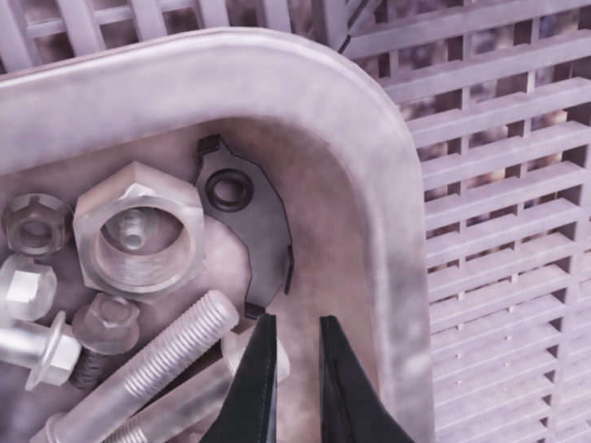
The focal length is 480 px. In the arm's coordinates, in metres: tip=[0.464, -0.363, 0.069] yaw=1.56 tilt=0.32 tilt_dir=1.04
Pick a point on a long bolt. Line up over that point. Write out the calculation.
Long bolt: at (194, 325)
Spot straight below the gripper: (259, 285)
Gap right in the image ≈ -0.017 m
Gap up in the image ≈ -0.004 m
Image right, in the arm's axes = (cos(yaw), sin(yaw)) = (cos(1.56), sin(1.56)) = (0.011, 1.000)
Image up, in the arm's axes = (-sin(yaw), cos(yaw)) = (-1.000, 0.011)
Move = gap right × image right + gap up × image up = -0.017 × (0.011, 1.000) + (-0.004) × (-1.000, 0.011) = (0.004, -0.017) m
Target = tip + move = (0.464, -0.363) + (0.004, -0.017) = (0.468, -0.380) m
Length of the move = √(0.004² + (-0.017)²) = 0.017 m
Lined up already (within 0.02 m)? 0.017 < 0.02, so yes
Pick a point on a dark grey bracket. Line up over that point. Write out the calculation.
Dark grey bracket: at (252, 219)
Spot straight below the gripper: (259, 285)
Gap right in the image ≈ -0.001 m
Gap up in the image ≈ 0.019 m
Image right, in the arm's axes = (cos(yaw), sin(yaw)) = (cos(1.56), sin(1.56)) = (0.011, 1.000)
Image up, in the arm's axes = (-sin(yaw), cos(yaw)) = (-1.000, 0.011)
Move = gap right × image right + gap up × image up = -0.001 × (0.011, 1.000) + 0.019 × (-1.000, 0.011) = (-0.019, -0.001) m
Target = tip + move = (0.464, -0.363) + (-0.019, -0.001) = (0.445, -0.364) m
Length of the move = √((-0.019)² + (-0.001)²) = 0.019 m
Lined up already (within 0.02 m)? 0.019 < 0.02, so yes
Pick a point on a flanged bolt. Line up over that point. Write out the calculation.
Flanged bolt: at (95, 322)
Spot straight below the gripper: (259, 285)
Gap right in the image ≈ -0.038 m
Gap up in the image ≈ 0.004 m
Image right, in the arm's axes = (cos(yaw), sin(yaw)) = (cos(1.56), sin(1.56)) = (0.011, 1.000)
Image up, in the arm's axes = (-sin(yaw), cos(yaw)) = (-1.000, 0.011)
Move = gap right × image right + gap up × image up = -0.038 × (0.011, 1.000) + 0.004 × (-1.000, 0.011) = (-0.004, -0.038) m
Target = tip + move = (0.464, -0.363) + (-0.004, -0.038) = (0.460, -0.401) m
Length of the move = √((-0.004)² + (-0.038)²) = 0.038 m
Lined up already (within 0.02 m)? 0.038 ≥ 0.02, so no
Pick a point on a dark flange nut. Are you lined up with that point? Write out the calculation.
Dark flange nut: at (34, 210)
Spot straight below the gripper: (259, 285)
Gap right in the image ≈ -0.045 m
Gap up in the image ≈ 0.029 m
Image right, in the arm's axes = (cos(yaw), sin(yaw)) = (cos(1.56), sin(1.56)) = (0.011, 1.000)
Image up, in the arm's axes = (-sin(yaw), cos(yaw)) = (-1.000, 0.011)
Move = gap right × image right + gap up × image up = -0.045 × (0.011, 1.000) + 0.029 × (-1.000, 0.011) = (-0.029, -0.045) m
Target = tip + move = (0.464, -0.363) + (-0.029, -0.045) = (0.435, -0.408) m
Length of the move = √((-0.029)² + (-0.045)²) = 0.054 m
Lined up (within 0.02 m)? 0.054 ≥ 0.02, so no
